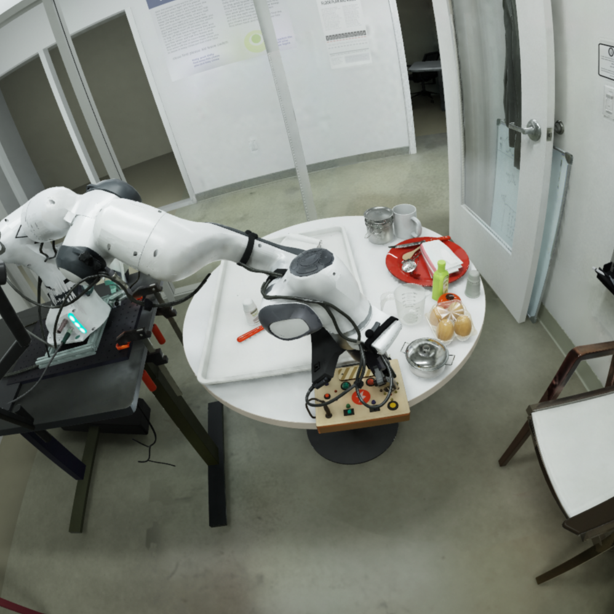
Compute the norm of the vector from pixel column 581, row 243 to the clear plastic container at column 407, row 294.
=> 101cm
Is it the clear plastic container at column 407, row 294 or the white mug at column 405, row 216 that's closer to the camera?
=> the clear plastic container
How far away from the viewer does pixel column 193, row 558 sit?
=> 123cm
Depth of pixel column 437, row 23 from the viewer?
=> 162cm
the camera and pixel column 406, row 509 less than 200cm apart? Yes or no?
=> yes
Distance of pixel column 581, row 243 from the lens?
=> 135cm
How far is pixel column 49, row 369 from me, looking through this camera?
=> 91cm
